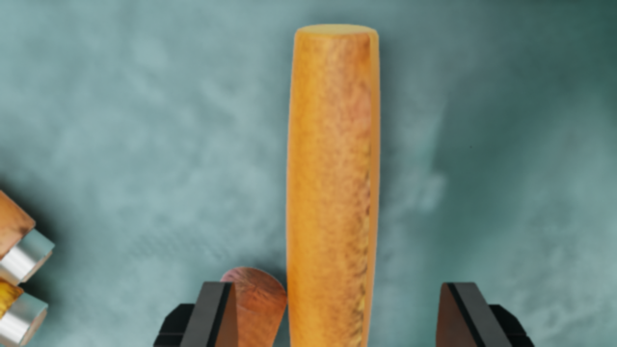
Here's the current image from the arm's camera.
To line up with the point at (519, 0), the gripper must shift right.
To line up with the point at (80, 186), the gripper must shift left.
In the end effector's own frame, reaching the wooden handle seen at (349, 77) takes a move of 0.4 centimetres to the right, 5.2 centimetres up and 3.6 centimetres forward.
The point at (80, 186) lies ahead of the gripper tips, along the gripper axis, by 6.3 centimetres.
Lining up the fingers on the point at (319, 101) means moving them 0.4 centimetres to the left and 4.5 centimetres up.
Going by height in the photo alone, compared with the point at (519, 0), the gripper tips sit lower.
